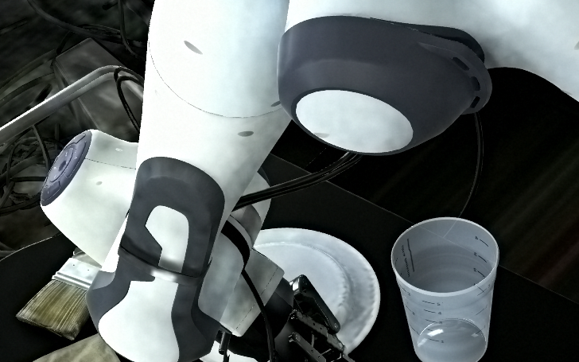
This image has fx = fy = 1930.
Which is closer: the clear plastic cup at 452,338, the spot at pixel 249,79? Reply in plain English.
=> When the clear plastic cup at 452,338 and the spot at pixel 249,79 are compared by distance to the camera, the closer is the spot at pixel 249,79.
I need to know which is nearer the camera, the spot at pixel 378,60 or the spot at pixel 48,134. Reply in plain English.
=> Comparing how far the spot at pixel 378,60 and the spot at pixel 48,134 are from the camera, the nearer is the spot at pixel 378,60.
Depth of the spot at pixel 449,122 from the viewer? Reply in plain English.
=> The spot at pixel 449,122 lies at roughly 1.09 m from the camera.
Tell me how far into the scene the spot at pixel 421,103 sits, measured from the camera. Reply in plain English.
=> The range from the camera to the spot at pixel 421,103 is 1.06 m.
